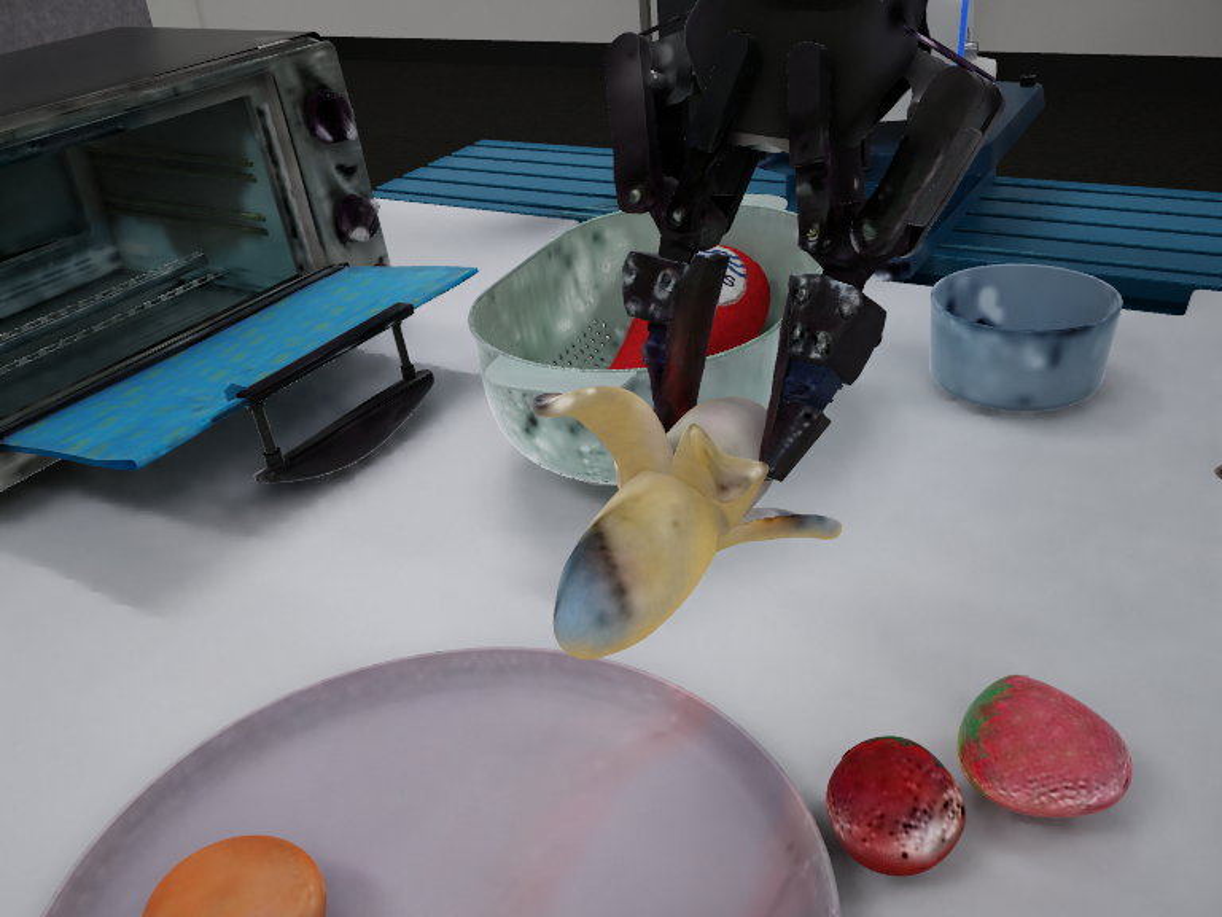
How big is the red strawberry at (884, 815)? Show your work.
Actual span ≈ 4.5 cm
Edge pixels: (847, 853), (939, 761)
Apparent span = √((939 − 847)² + (853 − 761)²) = 130 px
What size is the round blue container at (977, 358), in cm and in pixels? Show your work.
Actual span ≈ 10.3 cm
Edge pixels: (929, 333), (1111, 342)
Apparent span = √((1111 − 929)² + (342 − 333)²) = 182 px
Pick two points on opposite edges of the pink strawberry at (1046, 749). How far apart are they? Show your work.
Actual span ≈ 4.5 cm
Edge pixels: (1016, 811), (1073, 697)
Apparent span = √((1073 − 1016)² + (811 − 697)²) = 127 px
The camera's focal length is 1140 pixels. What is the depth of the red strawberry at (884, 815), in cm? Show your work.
Depth = focal length × actual span ÷ apparent span = 1140 × 4.5 ÷ 130 = 39.5 cm
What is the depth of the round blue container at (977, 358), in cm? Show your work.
Depth = focal length × actual span ÷ apparent span = 1140 × 10.3 ÷ 182 = 64.5 cm
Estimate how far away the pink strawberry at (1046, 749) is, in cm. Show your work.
Depth = focal length × actual span ÷ apparent span = 1140 × 4.5 ÷ 127 = 40.4 cm
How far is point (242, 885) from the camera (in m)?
0.365
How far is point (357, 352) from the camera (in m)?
0.838
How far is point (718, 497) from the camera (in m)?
0.327
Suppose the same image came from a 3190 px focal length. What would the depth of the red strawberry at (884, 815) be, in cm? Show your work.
Depth = focal length × actual span ÷ apparent span = 3190 × 4.5 ÷ 130 = 110.4 cm
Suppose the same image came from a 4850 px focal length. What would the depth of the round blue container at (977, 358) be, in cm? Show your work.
Depth = focal length × actual span ÷ apparent span = 4850 × 10.3 ÷ 182 = 274.5 cm
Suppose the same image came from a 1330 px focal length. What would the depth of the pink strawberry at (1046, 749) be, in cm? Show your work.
Depth = focal length × actual span ÷ apparent span = 1330 × 4.5 ÷ 127 = 47.1 cm
